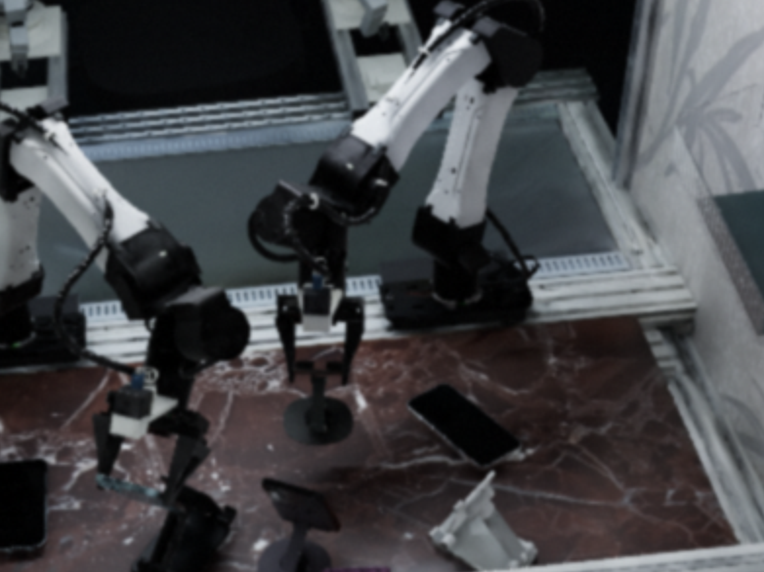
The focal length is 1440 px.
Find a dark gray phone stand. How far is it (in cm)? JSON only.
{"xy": [303, 420], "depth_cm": 172.4}
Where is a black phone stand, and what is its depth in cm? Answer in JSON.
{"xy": [165, 553], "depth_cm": 165.2}
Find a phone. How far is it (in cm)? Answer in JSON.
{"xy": [481, 451], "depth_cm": 176.3}
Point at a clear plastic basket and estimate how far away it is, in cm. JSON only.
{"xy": [721, 153], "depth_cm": 166.0}
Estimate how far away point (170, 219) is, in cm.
219.4
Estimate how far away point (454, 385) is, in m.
1.870
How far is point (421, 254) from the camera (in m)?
2.088
